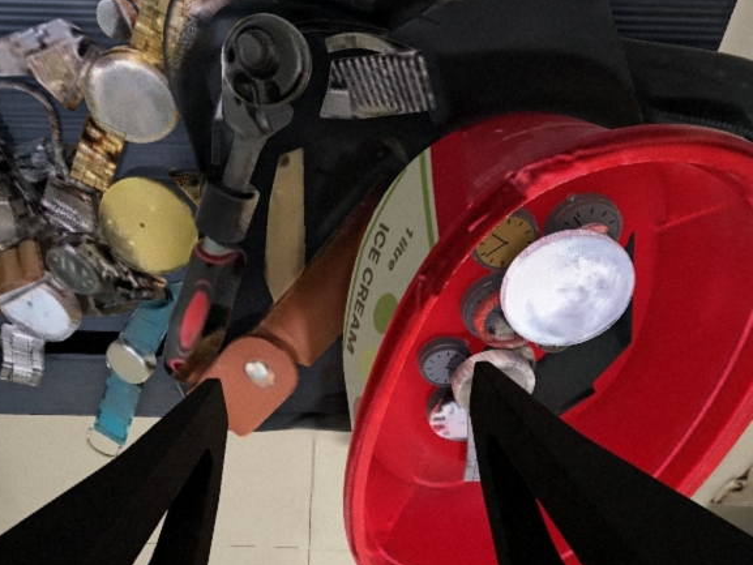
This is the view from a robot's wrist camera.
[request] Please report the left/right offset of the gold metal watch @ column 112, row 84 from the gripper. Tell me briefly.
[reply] From here, 0.08 m left.
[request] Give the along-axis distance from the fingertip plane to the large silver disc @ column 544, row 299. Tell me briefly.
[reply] Something like 0.07 m.
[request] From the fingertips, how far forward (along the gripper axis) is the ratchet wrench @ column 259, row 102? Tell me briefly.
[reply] Still 0.08 m.
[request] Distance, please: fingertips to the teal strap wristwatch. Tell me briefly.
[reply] About 0.16 m straight-line.
